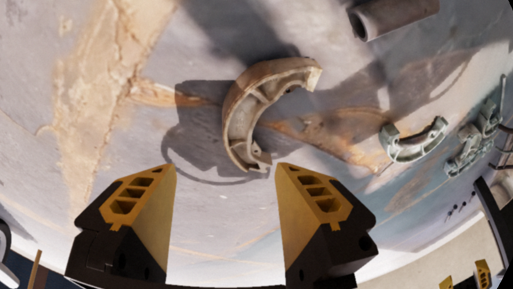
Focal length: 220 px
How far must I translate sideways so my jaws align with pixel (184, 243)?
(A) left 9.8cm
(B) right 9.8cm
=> A
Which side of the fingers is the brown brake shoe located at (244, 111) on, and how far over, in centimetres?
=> Right 1.5cm
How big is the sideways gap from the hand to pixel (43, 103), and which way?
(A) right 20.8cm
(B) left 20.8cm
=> B
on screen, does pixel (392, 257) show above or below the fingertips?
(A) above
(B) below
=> B
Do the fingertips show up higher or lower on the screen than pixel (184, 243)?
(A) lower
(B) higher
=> B
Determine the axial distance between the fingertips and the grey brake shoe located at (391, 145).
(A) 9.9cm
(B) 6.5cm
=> B
